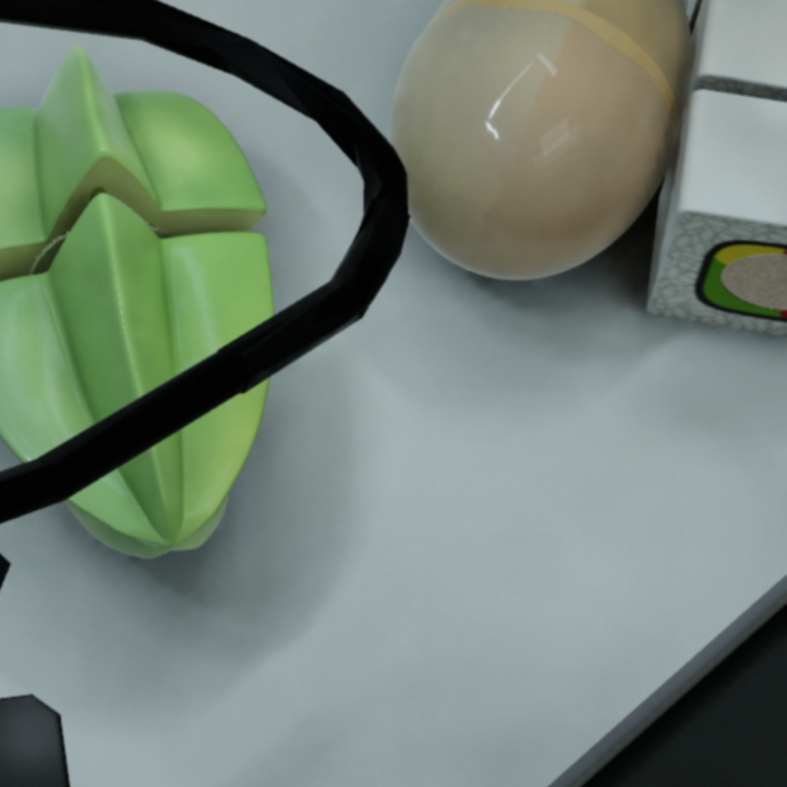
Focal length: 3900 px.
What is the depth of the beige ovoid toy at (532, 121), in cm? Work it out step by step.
Real size ≈ 4.3 cm
Edge pixels: (460, 266), (588, 11)
Apparent size = √((588 − 460)² + (266 − 11)²) = 285 px
Distance = focal length × real size ÷ apparent size = 3900 × 4.3 ÷ 285 = 58.8 cm
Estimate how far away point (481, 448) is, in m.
0.599
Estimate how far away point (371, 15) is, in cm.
63.1
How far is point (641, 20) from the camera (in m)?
0.588
